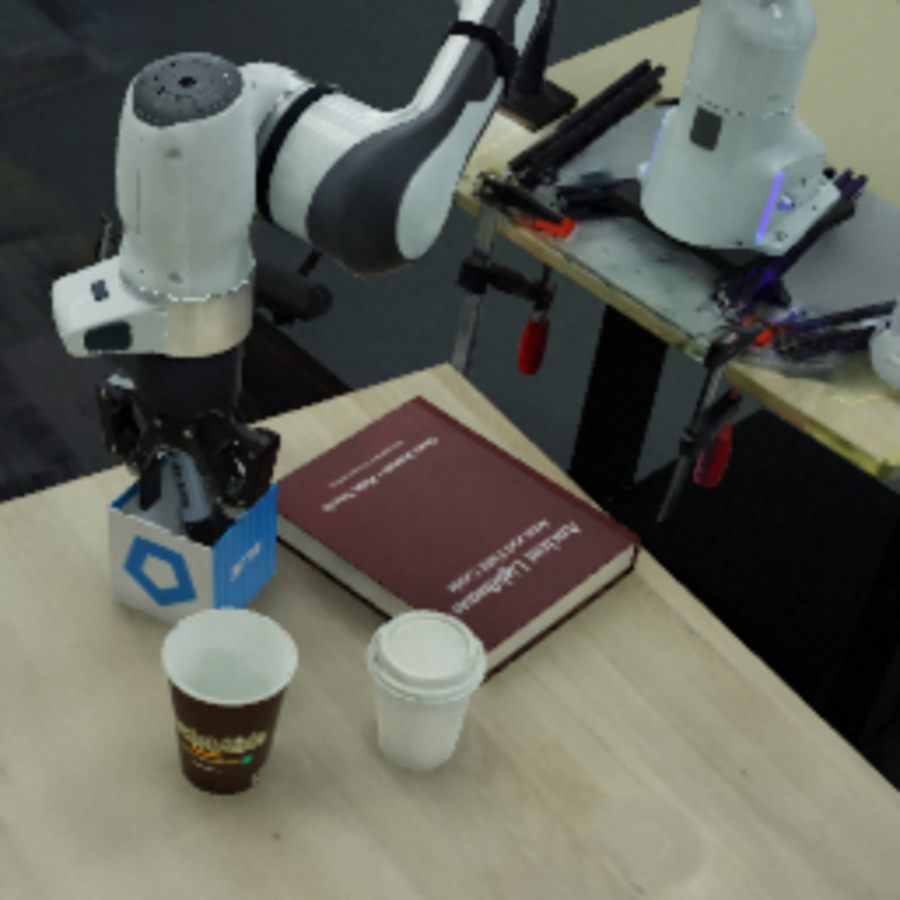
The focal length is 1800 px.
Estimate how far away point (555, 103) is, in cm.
203.9
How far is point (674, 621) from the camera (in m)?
1.428
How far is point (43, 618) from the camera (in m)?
1.354
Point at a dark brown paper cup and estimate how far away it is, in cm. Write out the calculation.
Location: (239, 674)
Opposite edges: (229, 610), (229, 794)
Apparent size = 794 - 610 = 184 px
Actual size ≈ 12.7 cm
Distance = focal length × actual size / apparent size = 1800 × 12.7 / 184 = 124.2 cm
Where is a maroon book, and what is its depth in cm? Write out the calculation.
Location: (492, 548)
Opposite edges: (329, 451), (570, 617)
Apparent size = √((570 - 329)² + (617 - 451)²) = 293 px
Actual size ≈ 24.4 cm
Distance = focal length × actual size / apparent size = 1800 × 24.4 / 293 = 149.9 cm
